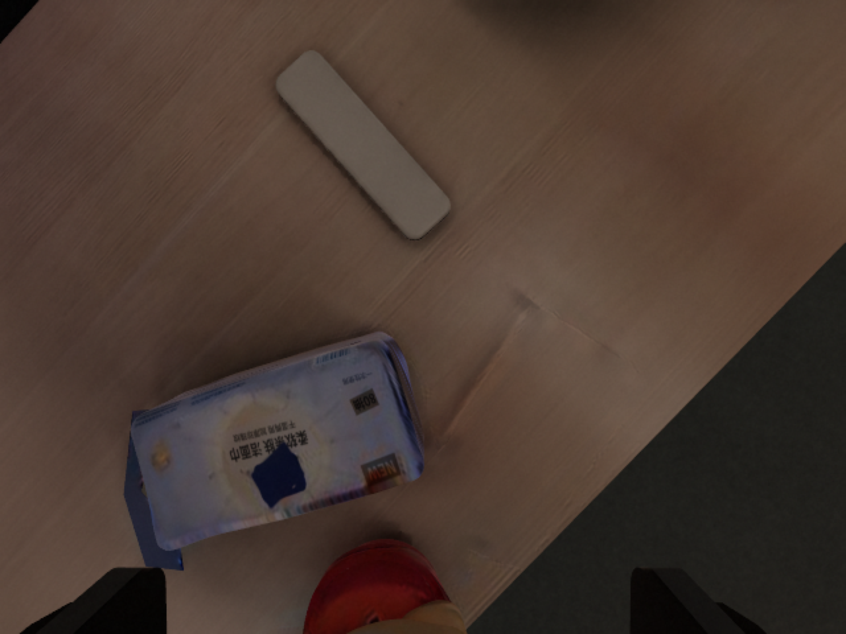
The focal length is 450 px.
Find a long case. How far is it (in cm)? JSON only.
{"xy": [410, 186], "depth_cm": 35.4}
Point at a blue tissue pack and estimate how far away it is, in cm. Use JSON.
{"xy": [298, 404], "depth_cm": 29.9}
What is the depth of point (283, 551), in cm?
38.2
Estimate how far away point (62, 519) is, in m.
0.38
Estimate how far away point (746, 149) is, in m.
0.37
